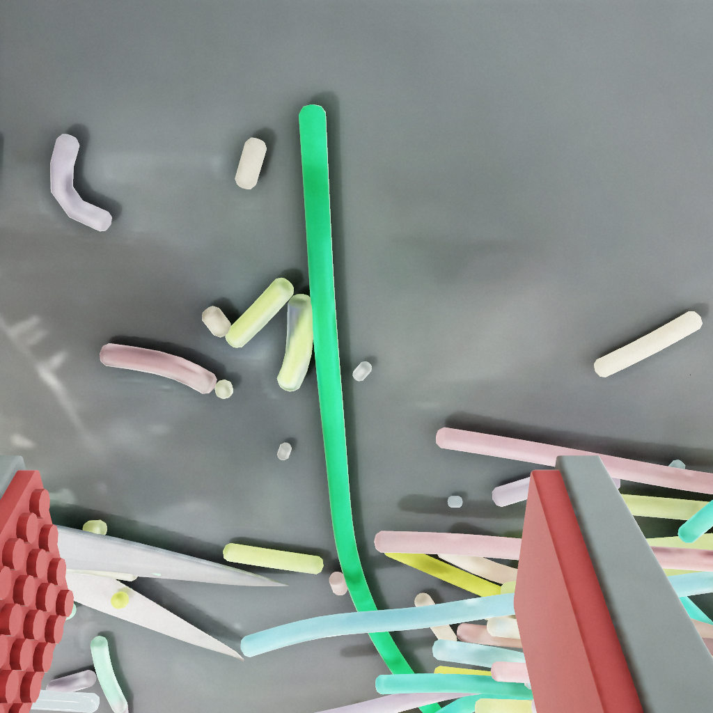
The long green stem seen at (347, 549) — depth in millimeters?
278 mm

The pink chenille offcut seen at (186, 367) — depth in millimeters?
244 mm

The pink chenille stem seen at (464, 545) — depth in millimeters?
266 mm

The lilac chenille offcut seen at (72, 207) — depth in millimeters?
218 mm

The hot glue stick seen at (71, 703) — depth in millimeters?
314 mm

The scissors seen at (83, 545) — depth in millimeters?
276 mm

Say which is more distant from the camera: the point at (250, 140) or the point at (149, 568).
the point at (149, 568)

